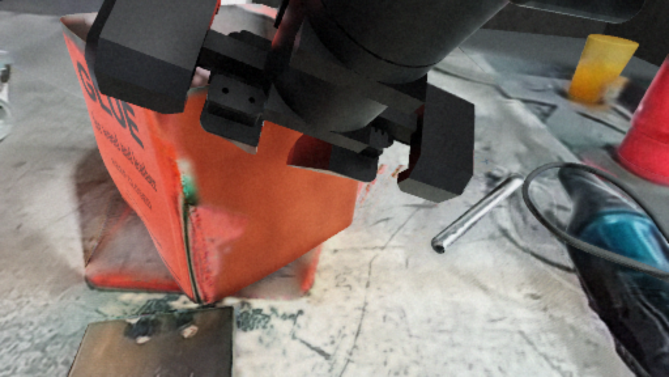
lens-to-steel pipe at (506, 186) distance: 571 millimeters.
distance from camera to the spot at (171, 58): 145 millimeters.
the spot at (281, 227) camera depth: 380 millimeters.
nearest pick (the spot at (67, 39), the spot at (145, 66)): The spot at (145, 66).
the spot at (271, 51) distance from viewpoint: 155 millimeters.
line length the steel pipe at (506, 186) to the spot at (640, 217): 164 millimeters.
